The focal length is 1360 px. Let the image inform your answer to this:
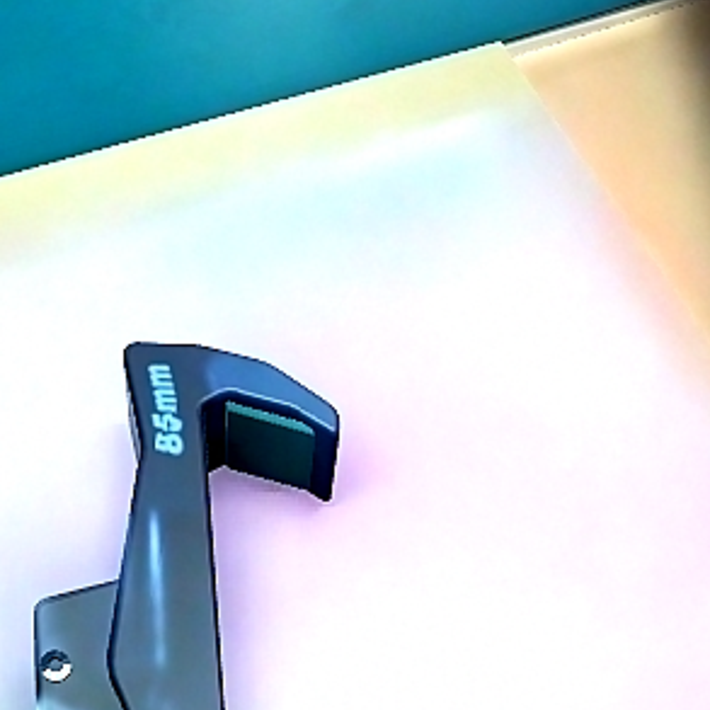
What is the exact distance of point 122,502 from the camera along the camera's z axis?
9.46 inches

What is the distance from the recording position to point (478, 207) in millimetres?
286

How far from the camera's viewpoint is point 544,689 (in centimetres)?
23.1

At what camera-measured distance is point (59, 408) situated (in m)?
0.249

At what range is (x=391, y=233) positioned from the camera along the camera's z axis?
27.9 cm

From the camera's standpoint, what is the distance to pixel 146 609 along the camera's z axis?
0.672 feet

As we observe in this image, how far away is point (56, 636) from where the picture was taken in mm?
203

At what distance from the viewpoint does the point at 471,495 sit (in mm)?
249

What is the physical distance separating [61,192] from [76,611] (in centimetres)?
9.9

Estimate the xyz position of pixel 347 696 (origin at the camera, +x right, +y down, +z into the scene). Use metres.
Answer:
(-0.001, 0.057, 0.226)

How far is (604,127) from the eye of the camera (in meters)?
0.304

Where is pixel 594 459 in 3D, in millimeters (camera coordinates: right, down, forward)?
(46, 20, 257)

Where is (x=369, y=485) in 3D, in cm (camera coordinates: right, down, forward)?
(0.3, 2.4, 24.8)
